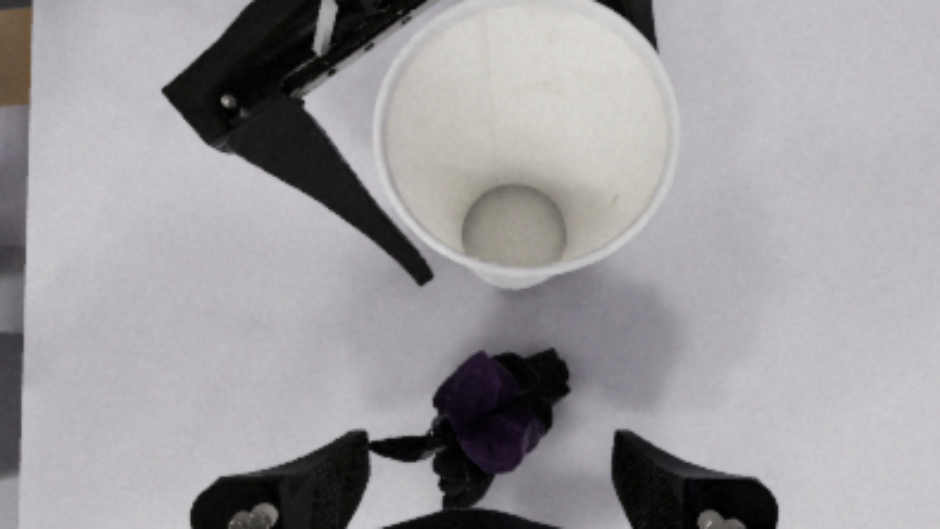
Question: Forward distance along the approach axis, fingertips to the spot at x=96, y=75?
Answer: 103 millimetres

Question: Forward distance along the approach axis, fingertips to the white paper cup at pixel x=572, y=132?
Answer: 21 millimetres

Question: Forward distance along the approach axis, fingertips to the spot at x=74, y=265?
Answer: 71 millimetres

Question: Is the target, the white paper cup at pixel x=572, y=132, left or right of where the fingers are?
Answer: Right

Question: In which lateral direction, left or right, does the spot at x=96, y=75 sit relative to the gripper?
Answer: Left

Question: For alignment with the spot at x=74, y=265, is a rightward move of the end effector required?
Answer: No

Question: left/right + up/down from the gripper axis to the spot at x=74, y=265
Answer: Left: 224 millimetres; up: 71 millimetres

